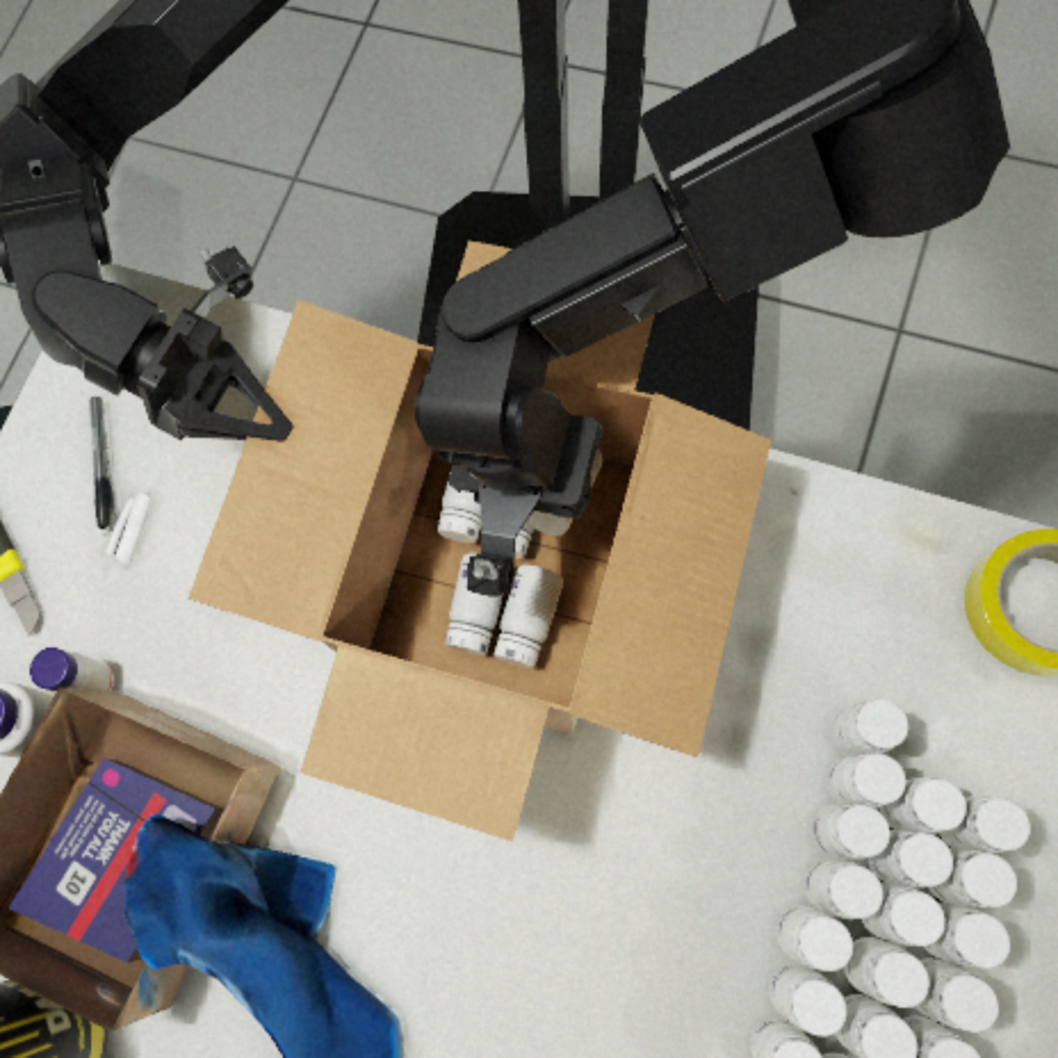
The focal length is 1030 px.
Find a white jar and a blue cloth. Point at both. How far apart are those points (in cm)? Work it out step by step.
White jar: pixel (951, 988), depth: about 67.4 cm
Blue cloth: pixel (304, 1011), depth: about 77.4 cm
Gap in the image plane: about 43.7 cm
Depth gap = 77.4 - 67.4 = 10.0 cm
Straight-line distance = sqrt(gap in the image plane^2 + depth gap^2) = sqrt(43.7^2 + 10.0^2) = 44.8 cm
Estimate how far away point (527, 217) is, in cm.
197.5
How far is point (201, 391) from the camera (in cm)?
74.1
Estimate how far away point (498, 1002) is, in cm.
78.4
